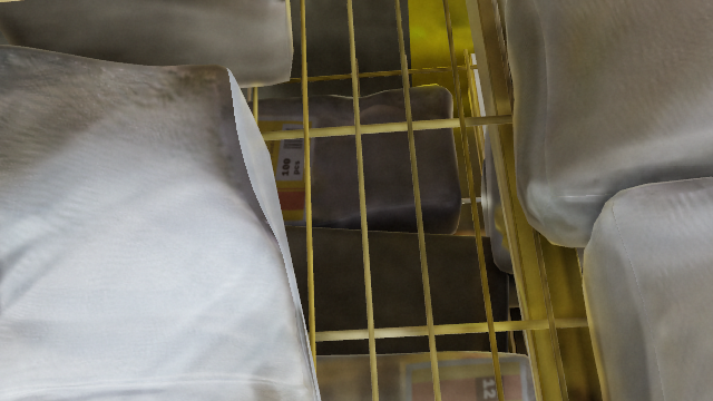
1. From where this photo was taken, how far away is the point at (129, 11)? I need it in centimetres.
37.6
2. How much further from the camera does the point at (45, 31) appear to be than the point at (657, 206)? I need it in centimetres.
8.6
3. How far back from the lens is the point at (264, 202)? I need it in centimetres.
33.6
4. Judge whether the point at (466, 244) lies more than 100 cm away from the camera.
no
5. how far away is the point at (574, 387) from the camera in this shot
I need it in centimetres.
34.6
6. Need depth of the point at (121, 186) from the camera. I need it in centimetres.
31.1
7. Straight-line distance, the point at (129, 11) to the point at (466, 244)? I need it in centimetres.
31.7
